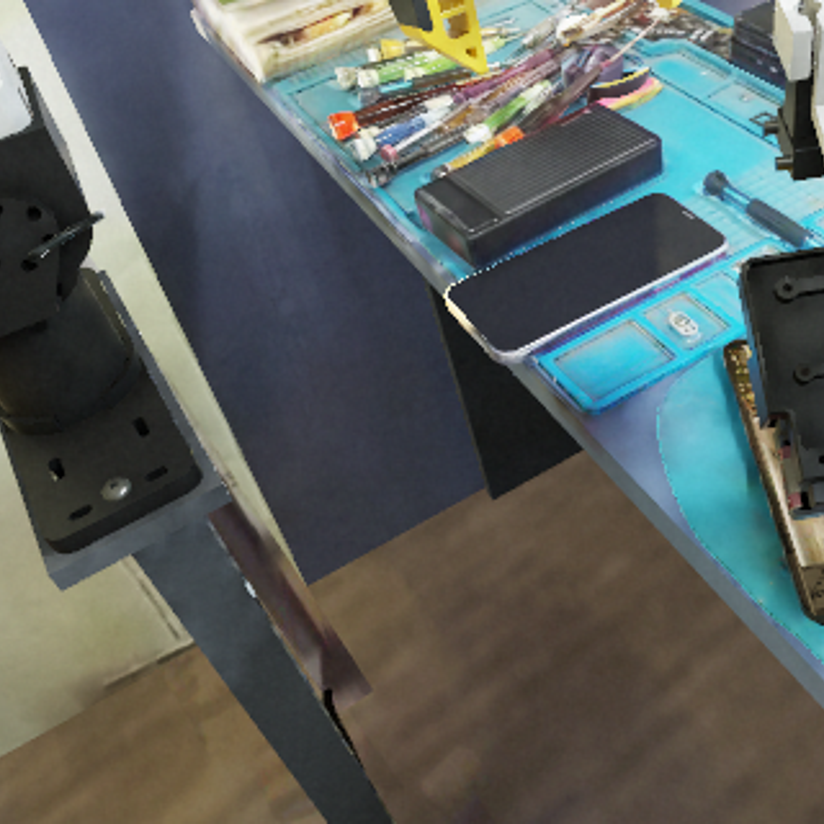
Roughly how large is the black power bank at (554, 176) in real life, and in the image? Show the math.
Real span ~ 13.8 cm
Endpoints: (435, 236), (648, 129)
Span in the image = sqrt((648 - 435)**2 + (236 - 129)**2) = 238 px
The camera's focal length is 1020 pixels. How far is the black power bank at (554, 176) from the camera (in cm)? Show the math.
Depth = focal length * real span / span in the image = 1020 * 13.8 / 238 = 59.1 cm
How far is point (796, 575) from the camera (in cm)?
38.5
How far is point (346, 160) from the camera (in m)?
0.659
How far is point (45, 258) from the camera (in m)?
0.422
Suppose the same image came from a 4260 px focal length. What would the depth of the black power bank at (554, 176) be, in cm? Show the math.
Depth = focal length * real span / span in the image = 4260 * 13.8 / 238 = 247.0 cm
